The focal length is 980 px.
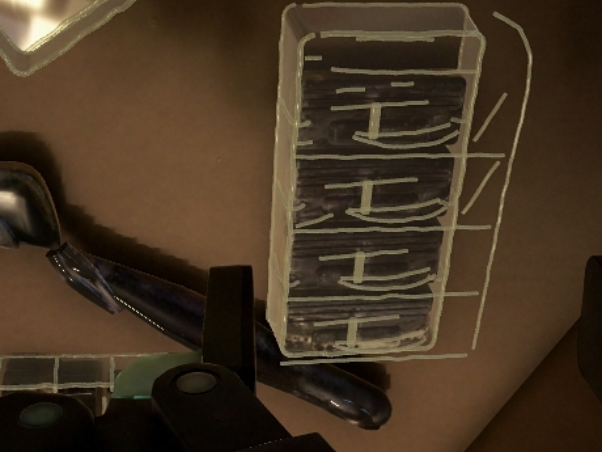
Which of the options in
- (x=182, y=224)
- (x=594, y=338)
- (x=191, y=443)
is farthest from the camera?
(x=182, y=224)

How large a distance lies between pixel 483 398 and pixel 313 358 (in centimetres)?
5.6

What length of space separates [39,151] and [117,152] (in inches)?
0.65

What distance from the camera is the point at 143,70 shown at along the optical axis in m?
0.21

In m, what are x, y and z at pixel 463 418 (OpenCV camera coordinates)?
(0.045, 0.053, 0.271)

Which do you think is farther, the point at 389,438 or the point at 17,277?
the point at 389,438

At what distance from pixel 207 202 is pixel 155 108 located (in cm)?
2.6

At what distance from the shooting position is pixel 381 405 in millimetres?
247

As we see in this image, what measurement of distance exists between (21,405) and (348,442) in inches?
6.44

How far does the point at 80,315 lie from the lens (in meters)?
0.23

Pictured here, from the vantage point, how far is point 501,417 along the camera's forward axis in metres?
0.27

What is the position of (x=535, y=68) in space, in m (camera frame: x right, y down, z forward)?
(0.053, -0.035, 0.223)

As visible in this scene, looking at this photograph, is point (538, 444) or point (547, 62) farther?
point (538, 444)

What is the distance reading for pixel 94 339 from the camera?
23.8 cm

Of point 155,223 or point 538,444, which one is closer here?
point 155,223

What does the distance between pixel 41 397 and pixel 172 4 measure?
0.354 feet

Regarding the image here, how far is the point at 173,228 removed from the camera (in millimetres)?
227

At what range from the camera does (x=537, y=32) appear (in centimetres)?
21.9

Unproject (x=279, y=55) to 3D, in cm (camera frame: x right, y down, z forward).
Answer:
(-0.5, -3.6, 21.1)

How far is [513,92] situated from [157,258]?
0.09 m

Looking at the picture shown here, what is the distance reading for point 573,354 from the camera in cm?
25.6

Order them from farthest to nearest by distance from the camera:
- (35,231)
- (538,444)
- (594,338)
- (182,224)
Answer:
(538,444)
(182,224)
(35,231)
(594,338)

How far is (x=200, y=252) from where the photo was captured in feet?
0.76
